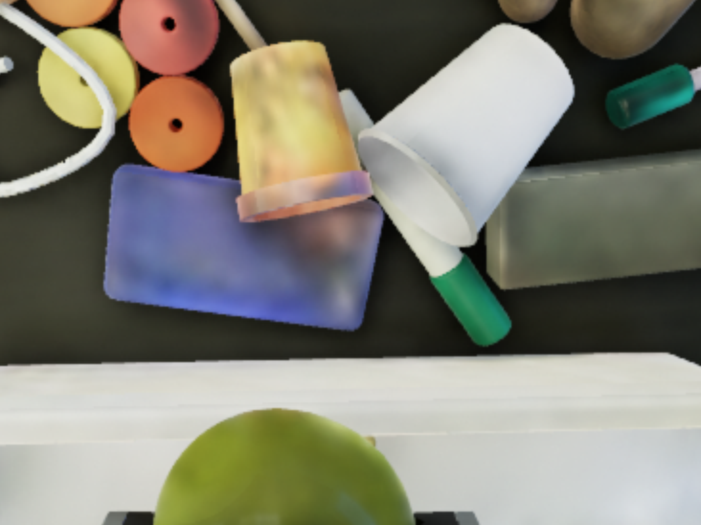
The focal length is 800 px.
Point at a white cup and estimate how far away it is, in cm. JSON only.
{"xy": [500, 92], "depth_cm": 26.9}
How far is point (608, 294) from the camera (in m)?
0.35
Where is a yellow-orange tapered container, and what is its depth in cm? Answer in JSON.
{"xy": [309, 144], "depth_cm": 26.8}
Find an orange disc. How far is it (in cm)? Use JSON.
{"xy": [182, 100], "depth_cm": 30.2}
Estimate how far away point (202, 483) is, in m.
0.17
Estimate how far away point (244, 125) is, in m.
0.28
